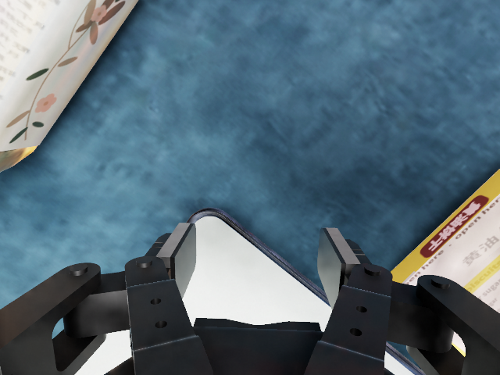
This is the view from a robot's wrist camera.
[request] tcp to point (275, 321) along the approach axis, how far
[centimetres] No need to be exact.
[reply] 4
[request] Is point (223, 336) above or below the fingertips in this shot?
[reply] Below
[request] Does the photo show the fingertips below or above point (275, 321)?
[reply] Above
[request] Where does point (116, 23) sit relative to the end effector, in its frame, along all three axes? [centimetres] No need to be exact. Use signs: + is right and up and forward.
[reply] (-7, 10, 4)
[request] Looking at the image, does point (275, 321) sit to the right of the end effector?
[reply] Yes
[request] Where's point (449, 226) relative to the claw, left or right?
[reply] right
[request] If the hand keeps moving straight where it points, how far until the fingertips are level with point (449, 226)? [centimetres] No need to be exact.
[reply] 4
